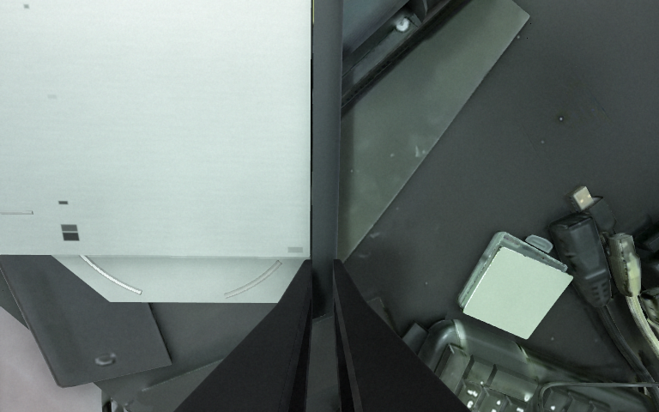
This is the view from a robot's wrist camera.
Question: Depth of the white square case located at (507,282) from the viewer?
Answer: 18 centimeters.

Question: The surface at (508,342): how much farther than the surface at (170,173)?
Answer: 10 centimeters.

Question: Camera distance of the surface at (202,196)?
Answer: 10 centimeters.

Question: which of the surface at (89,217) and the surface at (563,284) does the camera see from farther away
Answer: The surface at (563,284).

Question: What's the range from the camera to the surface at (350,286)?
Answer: 8 centimeters.

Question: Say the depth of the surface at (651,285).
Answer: 19 centimeters.

